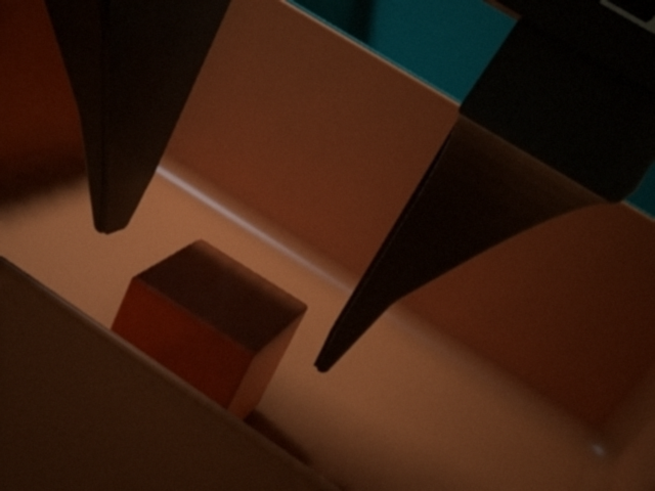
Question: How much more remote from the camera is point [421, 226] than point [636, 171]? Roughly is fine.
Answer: Behind point [636, 171], at a greater camera distance, sits point [421, 226], by 2 inches.

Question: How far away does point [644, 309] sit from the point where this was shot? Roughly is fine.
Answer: The distance between the lens and point [644, 309] is 11 inches.

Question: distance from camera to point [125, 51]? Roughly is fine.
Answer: In this image, the depth of point [125, 51] is roughly 7 inches.

